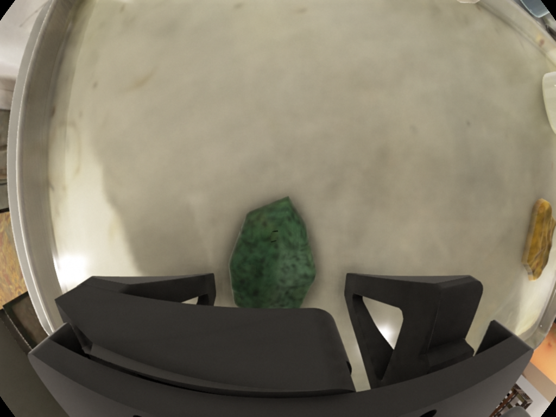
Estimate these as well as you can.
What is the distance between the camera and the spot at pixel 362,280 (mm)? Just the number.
97
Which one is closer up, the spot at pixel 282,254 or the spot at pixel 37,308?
spot at pixel 282,254
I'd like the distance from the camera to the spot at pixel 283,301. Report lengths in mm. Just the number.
124
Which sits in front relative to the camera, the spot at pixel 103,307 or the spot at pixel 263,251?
spot at pixel 103,307
